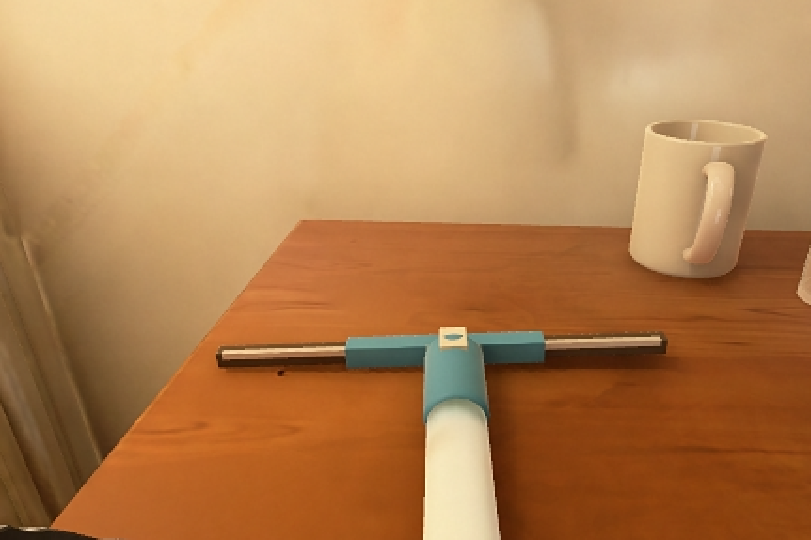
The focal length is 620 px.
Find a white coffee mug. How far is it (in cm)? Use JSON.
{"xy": [678, 224], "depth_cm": 44.1}
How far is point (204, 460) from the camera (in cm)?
28.6
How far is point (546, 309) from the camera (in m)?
0.42
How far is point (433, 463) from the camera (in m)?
0.25
